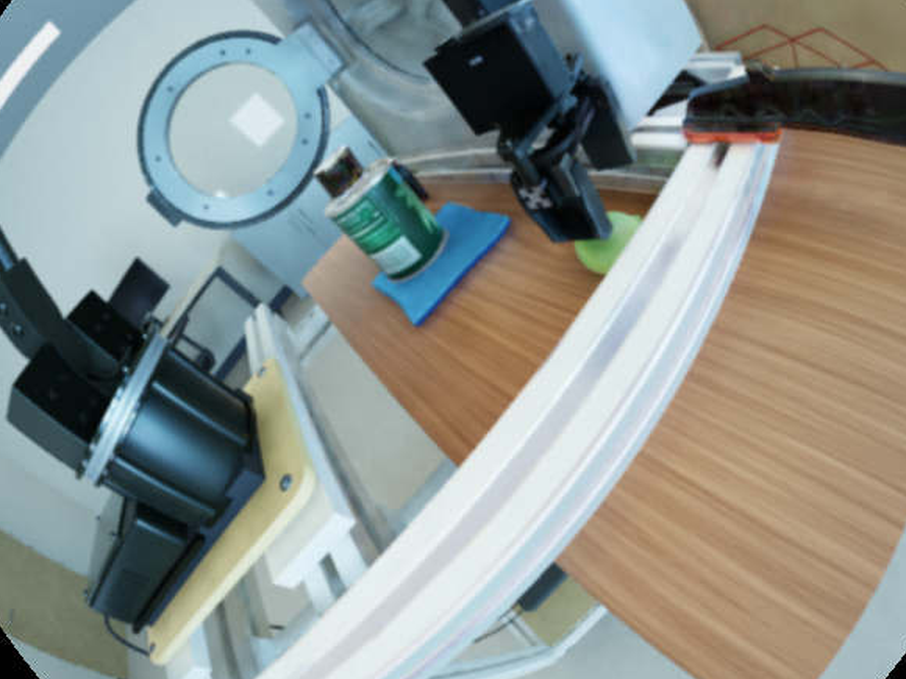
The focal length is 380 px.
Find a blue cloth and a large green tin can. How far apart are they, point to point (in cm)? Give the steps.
Blue cloth: at (469, 227), depth ≈ 30.8 cm
Large green tin can: at (399, 231), depth ≈ 28.2 cm
Difference across the image ≈ 5.5 cm
Depth difference = 30.8 - 28.2 = 2.6 cm
Straight-line distance = √(difference across the image² + depth difference²) = √(5.5² + 2.6²) = 6.1 cm
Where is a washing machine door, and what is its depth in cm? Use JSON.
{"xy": [246, 133], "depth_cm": 36.2}
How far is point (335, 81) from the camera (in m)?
0.388
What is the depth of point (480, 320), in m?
0.238
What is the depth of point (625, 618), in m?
0.096
